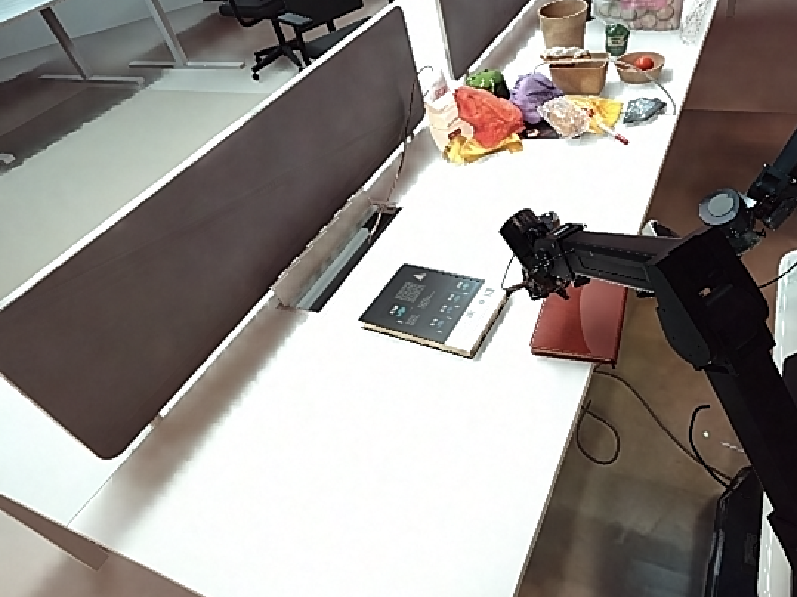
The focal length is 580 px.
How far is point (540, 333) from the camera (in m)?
1.014
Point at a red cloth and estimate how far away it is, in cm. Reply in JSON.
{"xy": [493, 118], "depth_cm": 151.8}
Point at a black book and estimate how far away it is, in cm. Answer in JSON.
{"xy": [454, 330], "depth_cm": 105.0}
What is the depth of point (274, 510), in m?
0.872
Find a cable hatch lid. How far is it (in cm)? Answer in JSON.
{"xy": [311, 268], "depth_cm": 127.5}
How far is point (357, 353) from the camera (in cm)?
108.1
